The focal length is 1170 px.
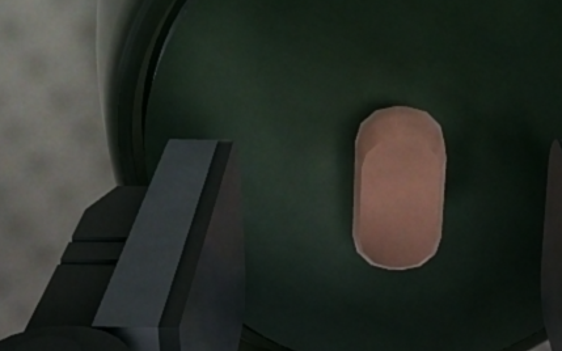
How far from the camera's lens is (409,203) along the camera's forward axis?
134mm

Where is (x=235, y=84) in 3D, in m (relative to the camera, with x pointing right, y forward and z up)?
(-0.006, 0.144, 0.011)

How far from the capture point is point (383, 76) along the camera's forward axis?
140mm

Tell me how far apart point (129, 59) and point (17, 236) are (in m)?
0.093

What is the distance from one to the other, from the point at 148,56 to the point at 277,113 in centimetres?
2.0

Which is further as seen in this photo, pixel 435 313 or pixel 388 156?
pixel 435 313

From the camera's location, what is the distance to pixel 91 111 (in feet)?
0.725

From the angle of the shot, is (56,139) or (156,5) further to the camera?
(56,139)

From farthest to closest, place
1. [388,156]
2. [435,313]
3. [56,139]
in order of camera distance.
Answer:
[56,139] → [435,313] → [388,156]

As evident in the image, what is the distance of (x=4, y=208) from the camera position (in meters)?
0.231

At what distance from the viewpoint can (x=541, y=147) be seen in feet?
0.471

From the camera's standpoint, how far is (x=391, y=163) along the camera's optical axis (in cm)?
13.2

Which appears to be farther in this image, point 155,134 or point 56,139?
point 56,139

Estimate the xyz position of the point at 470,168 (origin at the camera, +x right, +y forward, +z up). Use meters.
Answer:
(0.024, 0.145, 0.001)

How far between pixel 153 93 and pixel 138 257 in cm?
5.3

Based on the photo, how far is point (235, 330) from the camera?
122mm

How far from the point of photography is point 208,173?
4.42 inches

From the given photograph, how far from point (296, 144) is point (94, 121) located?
85 millimetres

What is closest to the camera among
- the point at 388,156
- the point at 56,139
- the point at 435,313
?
the point at 388,156

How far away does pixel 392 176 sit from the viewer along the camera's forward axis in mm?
133

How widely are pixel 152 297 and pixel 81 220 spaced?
0.023 metres

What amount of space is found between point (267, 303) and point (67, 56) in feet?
0.260

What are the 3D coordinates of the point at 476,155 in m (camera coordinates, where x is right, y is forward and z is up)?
(0.024, 0.144, 0.002)
